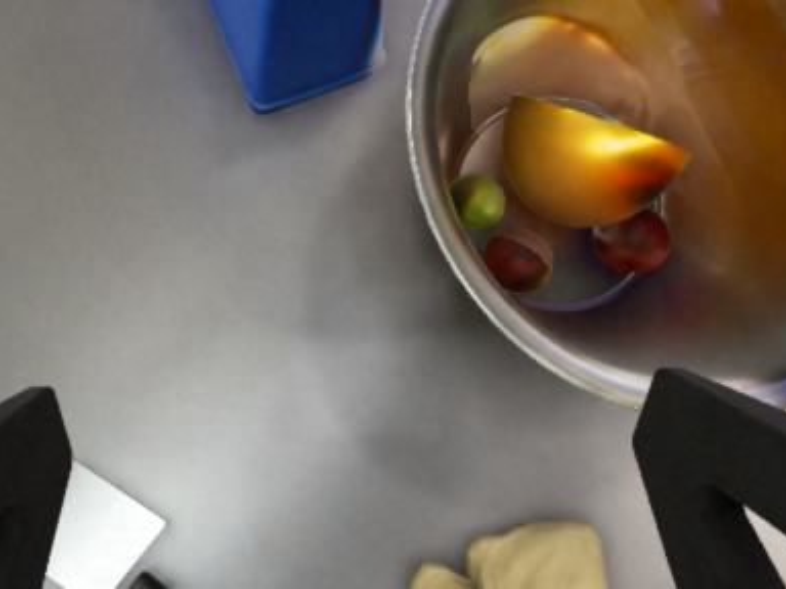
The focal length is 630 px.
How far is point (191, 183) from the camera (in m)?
0.285
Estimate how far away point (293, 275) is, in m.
0.284
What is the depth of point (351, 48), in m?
0.262
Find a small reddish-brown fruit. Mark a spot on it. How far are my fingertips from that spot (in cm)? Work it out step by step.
Where the fingertips would meet: pixel (351, 412), depth ≈ 8.8 cm
Small reddish-brown fruit: pixel (510, 254), depth ≈ 26.2 cm
Forward = object depth − fingertip depth = 26.2 − 8.8 = 17.4 cm
Right of the fingertips ≈ 7.3 cm
Down from the fingertips ≈ -3.3 cm
Total distance = √(forward² + right² + down²) = √(17.4² + 7.3² + (-3.3)²) = 19.2 cm
